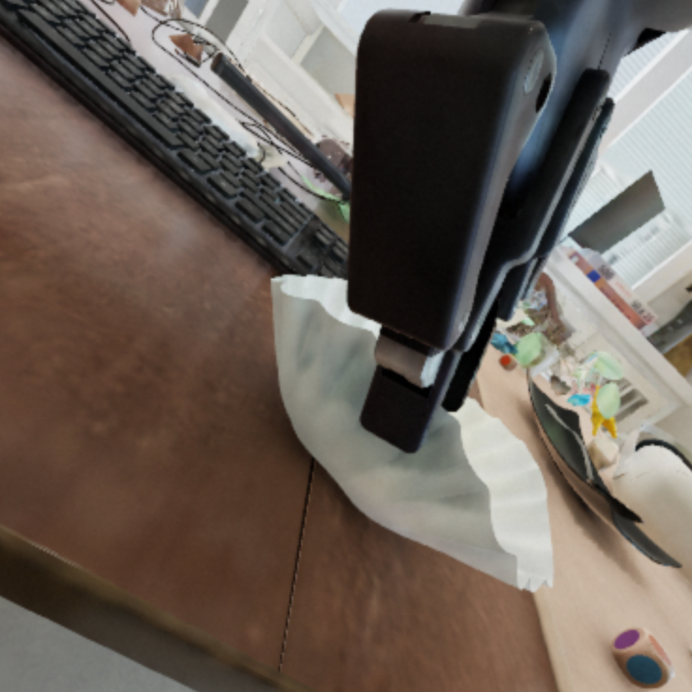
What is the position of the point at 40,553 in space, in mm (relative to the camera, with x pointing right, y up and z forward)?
(-68, -46, 92)

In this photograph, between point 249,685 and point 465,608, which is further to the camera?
point 465,608

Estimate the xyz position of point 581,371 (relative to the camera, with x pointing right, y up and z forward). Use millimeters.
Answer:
(383, -45, 726)

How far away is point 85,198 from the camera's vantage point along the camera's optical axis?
20.8 cm

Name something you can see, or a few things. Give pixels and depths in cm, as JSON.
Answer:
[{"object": "long black pole", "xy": [328, 170], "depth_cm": 57.5}, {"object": "white vr headset", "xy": [681, 493], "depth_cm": 50.4}, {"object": "black curved tray", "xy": [572, 454], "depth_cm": 52.8}, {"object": "artificial flowers", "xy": [538, 345], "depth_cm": 76.9}, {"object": "black keyboard", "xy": [115, 79], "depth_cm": 30.4}]

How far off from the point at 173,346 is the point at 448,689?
0.530ft

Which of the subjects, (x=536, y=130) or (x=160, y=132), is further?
(x=160, y=132)

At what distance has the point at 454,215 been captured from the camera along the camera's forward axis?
0.079 metres

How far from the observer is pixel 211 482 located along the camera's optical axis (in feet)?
0.457

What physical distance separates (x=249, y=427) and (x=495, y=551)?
9.9cm

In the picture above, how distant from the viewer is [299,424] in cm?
18.3

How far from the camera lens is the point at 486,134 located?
0.069 m

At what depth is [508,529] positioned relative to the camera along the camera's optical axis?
19.0cm

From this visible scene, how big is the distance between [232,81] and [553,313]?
1556 mm

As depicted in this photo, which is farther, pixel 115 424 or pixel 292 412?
pixel 292 412

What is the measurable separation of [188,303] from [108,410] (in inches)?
3.33

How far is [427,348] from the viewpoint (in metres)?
0.112

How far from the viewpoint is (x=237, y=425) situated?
0.168 m
